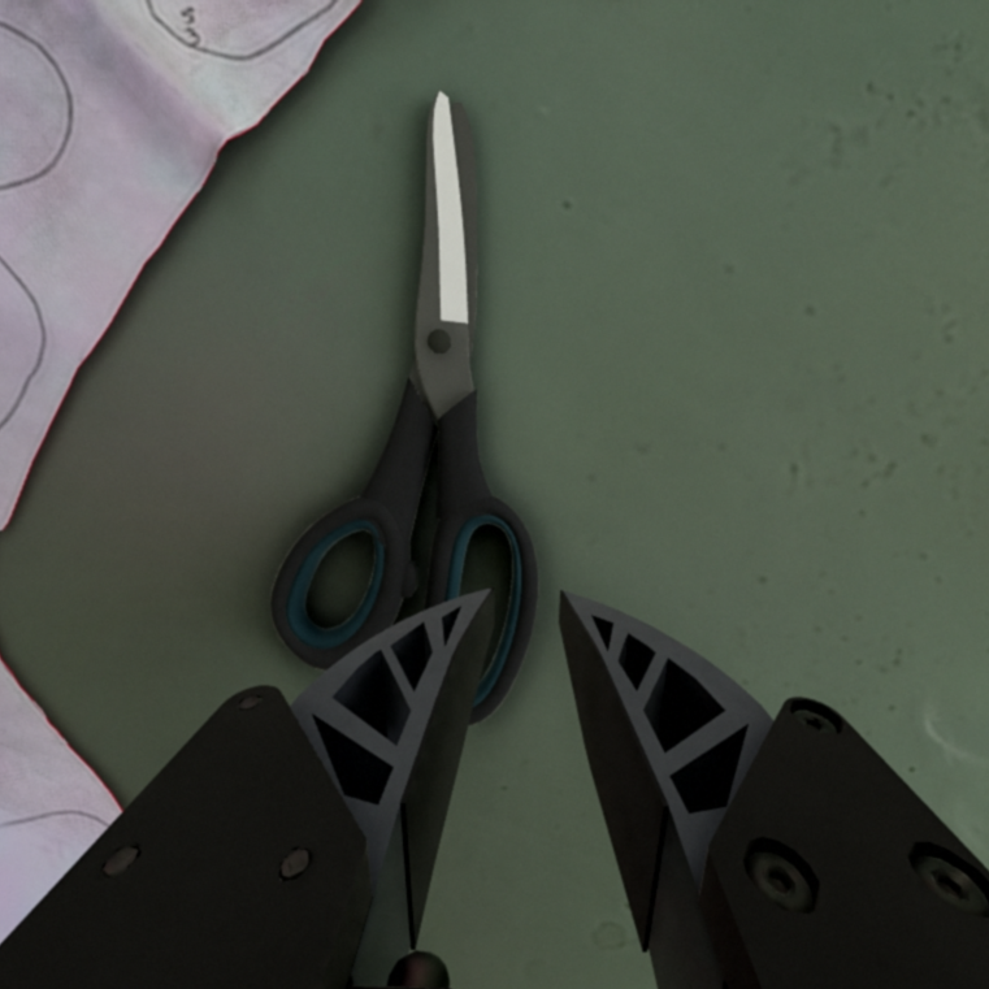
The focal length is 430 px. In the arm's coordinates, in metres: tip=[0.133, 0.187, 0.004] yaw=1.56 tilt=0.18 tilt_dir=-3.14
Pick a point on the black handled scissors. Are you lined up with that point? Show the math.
Black handled scissors: at (413, 445)
Where the gripper would land: (524, 593)
Gap right in the picture ≈ -0.040 m
Gap up in the picture ≈ 0.052 m
Picture right, in the arm's axes = (cos(yaw), sin(yaw)) = (cos(1.56), sin(1.56)) = (0.011, 1.000)
Picture up, in the arm's axes = (-sin(yaw), cos(yaw)) = (-1.000, 0.011)
Move = gap right × picture right + gap up × picture up = -0.040 × (0.011, 1.000) + 0.052 × (-1.000, 0.011) = (-0.052, -0.039) m
Target = tip + move = (0.133, 0.187) + (-0.052, -0.039) = (0.081, 0.148) m
Distance to move = √((-0.052)² + (-0.039)²) = 0.065 m
Lined up (within 0.02 m)? 0.065 ≥ 0.02, so no
